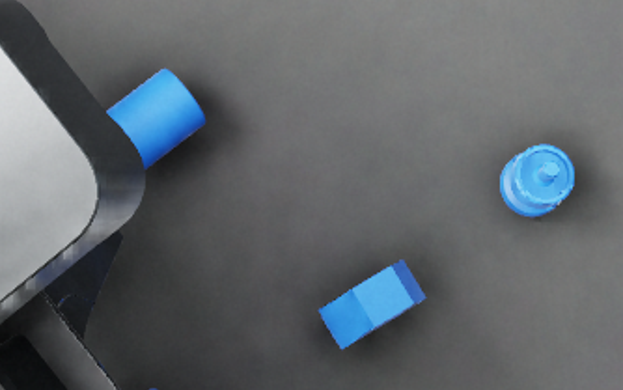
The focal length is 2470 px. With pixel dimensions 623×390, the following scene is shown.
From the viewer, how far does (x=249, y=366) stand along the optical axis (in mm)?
537

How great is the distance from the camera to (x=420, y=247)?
1.789ft

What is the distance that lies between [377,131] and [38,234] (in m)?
0.17

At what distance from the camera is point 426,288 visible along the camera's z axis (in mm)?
544

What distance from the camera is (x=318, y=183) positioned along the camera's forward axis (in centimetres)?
54.5

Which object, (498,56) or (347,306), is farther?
(498,56)

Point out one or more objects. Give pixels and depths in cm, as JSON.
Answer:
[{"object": "blue block", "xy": [396, 280], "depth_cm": 51.6}, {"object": "small blue stepped cylinder", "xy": [534, 189], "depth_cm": 53.6}]

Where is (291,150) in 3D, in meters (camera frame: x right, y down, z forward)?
(-0.004, -0.010, 0.545)

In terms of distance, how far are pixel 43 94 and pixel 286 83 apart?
159 millimetres

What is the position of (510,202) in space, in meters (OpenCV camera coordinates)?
(0.044, 0.002, 0.546)

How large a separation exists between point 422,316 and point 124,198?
0.488ft

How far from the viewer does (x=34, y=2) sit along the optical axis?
54.3cm

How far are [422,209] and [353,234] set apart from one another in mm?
16

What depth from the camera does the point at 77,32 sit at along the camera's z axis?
0.54m

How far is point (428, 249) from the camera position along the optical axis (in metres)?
0.55

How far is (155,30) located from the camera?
54.6 cm
